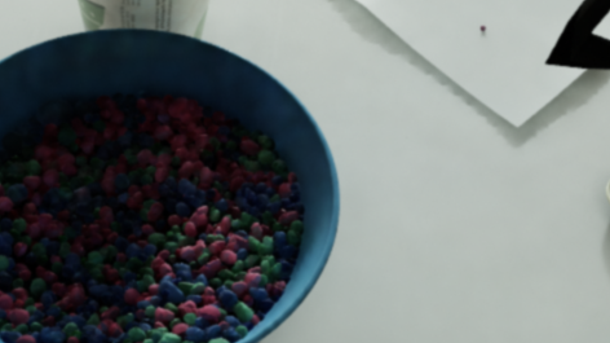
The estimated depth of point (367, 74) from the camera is 23.1 inches.
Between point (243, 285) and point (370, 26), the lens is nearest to point (243, 285).
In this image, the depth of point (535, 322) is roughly 19.9 inches.
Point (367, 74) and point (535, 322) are 6.3 inches apart.
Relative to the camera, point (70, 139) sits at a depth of 19.4 inches.
